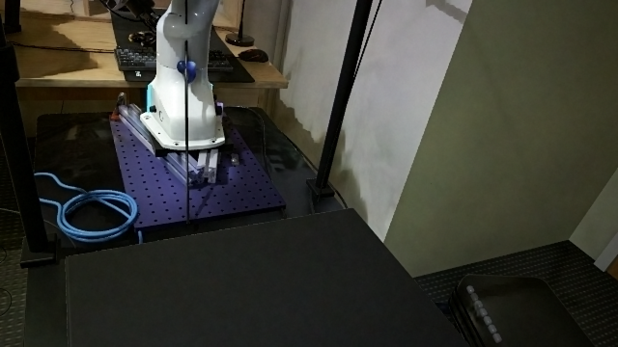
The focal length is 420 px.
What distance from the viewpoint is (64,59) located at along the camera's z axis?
4.180ft

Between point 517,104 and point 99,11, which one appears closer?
point 517,104

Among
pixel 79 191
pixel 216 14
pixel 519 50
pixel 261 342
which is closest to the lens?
pixel 261 342

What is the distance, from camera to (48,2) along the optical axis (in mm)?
1663

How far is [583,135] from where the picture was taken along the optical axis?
1754 mm

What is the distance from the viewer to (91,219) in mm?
767

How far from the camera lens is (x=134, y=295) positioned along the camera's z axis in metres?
0.541

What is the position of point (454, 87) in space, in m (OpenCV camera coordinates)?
(0.450, -0.267, 1.286)

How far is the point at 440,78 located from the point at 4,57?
108.9 centimetres

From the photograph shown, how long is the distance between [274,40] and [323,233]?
1778 mm

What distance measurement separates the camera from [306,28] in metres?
2.026

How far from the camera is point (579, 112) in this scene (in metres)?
1.643

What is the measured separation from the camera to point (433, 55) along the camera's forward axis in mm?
1279

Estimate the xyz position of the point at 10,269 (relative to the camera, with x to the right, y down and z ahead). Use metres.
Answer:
(-1.080, 0.347, 1.502)

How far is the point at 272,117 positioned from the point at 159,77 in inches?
63.86

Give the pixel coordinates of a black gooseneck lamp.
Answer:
(233,40)

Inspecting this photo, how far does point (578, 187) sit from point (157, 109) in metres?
1.976

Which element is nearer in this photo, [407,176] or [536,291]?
[407,176]
